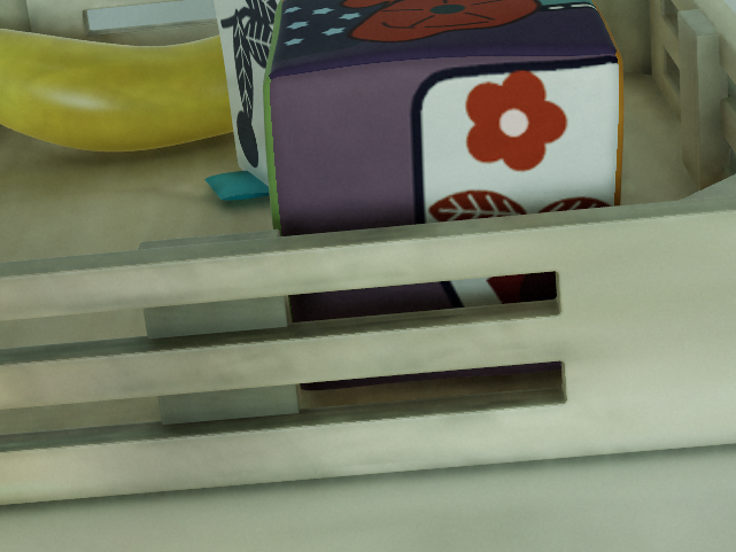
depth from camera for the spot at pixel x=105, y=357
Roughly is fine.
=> approximately 33 cm
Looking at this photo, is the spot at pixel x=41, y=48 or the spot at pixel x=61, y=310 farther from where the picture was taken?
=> the spot at pixel x=41, y=48
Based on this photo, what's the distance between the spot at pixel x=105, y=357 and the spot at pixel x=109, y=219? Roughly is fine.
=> approximately 17 cm
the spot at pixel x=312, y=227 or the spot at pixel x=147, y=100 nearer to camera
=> the spot at pixel x=312, y=227
